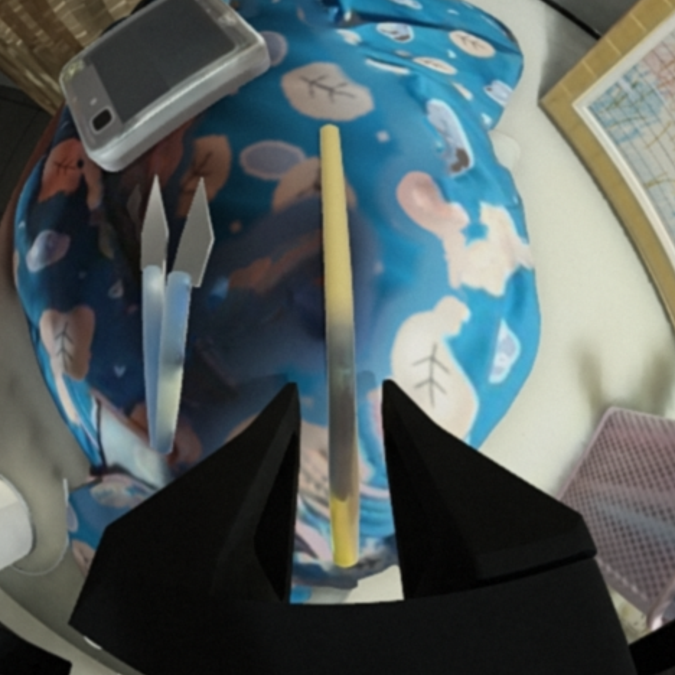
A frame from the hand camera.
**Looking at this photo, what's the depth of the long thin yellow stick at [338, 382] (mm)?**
Somewhere near 122 millimeters.

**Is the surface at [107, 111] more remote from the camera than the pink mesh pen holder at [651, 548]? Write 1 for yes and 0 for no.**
1

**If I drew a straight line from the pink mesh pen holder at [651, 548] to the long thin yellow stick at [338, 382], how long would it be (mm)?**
roughly 136 millimeters

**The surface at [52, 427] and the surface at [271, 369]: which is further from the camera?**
The surface at [52, 427], by depth.

